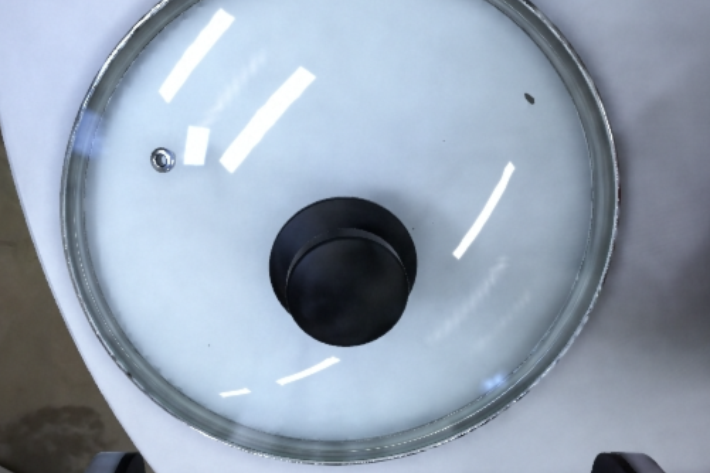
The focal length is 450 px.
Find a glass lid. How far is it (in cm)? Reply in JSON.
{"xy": [223, 166], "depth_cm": 17.4}
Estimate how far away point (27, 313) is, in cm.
105.1
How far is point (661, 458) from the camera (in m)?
0.256
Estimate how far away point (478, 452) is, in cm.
25.5
